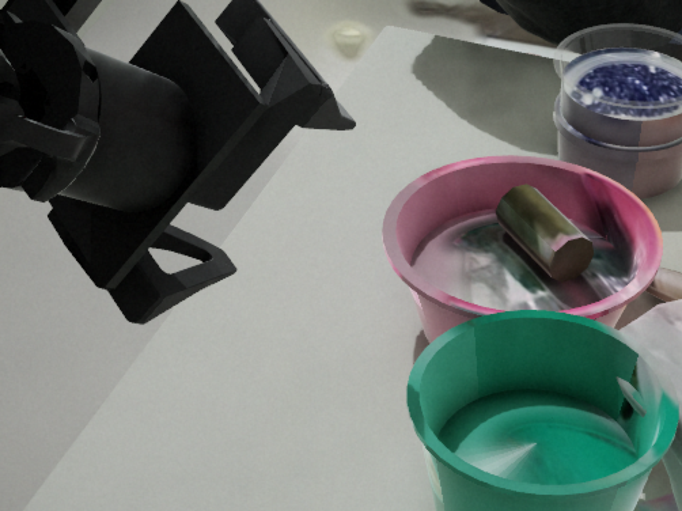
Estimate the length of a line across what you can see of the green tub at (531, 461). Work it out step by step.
True size ≈ 12.2 cm
Edges: (409, 375), (639, 497)
Apparent size = √((639 - 409)² + (497 - 375)²) = 260 px
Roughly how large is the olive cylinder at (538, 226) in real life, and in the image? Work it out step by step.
True size ≈ 6.5 cm
Edges: (505, 193), (583, 271)
Apparent size = √((583 - 505)² + (271 - 193)²) = 110 px
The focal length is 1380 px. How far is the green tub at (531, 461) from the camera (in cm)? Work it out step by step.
Depth = focal length · true size / apparent size = 1380 · 12.2 / 260 = 64.8 cm
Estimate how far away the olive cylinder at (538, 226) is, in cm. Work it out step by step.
Depth = focal length · true size / apparent size = 1380 · 6.5 / 110 = 81.5 cm
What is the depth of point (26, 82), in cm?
52.0
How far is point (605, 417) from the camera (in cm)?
70.3
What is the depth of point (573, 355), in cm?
70.5
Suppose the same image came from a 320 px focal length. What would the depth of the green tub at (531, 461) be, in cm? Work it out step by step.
Depth = focal length · true size / apparent size = 320 · 12.2 / 260 = 15.0 cm
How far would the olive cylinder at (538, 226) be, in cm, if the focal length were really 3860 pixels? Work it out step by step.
Depth = focal length · true size / apparent size = 3860 · 6.5 / 110 = 228.1 cm
